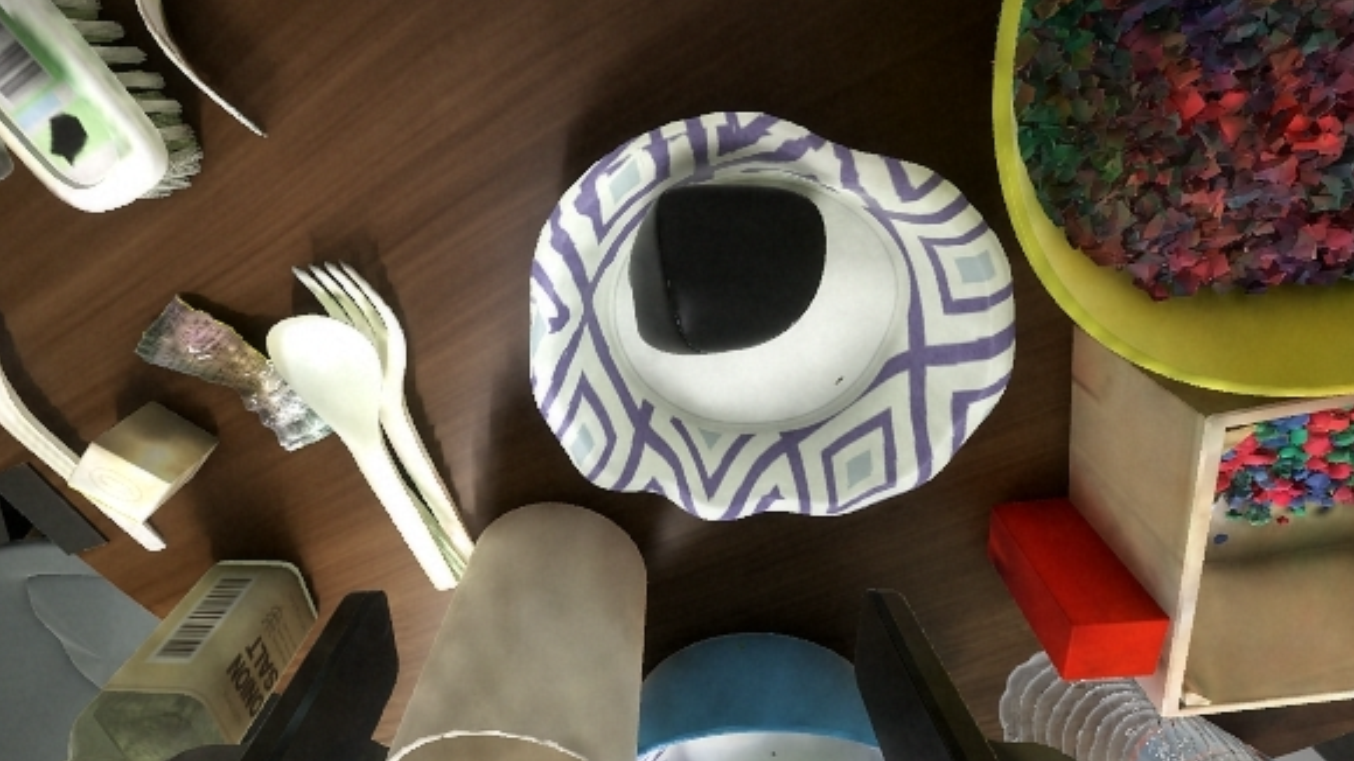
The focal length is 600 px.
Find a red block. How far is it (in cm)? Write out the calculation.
Location: (1058, 573)
Endpoints: (1025, 617), (1120, 560)
Size in pixels = √((1120 − 1025)² + (617 − 560)²) = 111 px
True size ≈ 3.9 cm
Depth = focal length × true size / size in pixels = 600 × 3.9 / 111 = 21.1 cm
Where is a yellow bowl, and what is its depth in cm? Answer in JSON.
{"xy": [1292, 316], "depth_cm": 15.7}
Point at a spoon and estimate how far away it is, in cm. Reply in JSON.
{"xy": [344, 362], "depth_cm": 22.8}
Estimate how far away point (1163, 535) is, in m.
0.187
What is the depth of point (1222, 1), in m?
0.143
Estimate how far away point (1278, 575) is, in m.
0.239
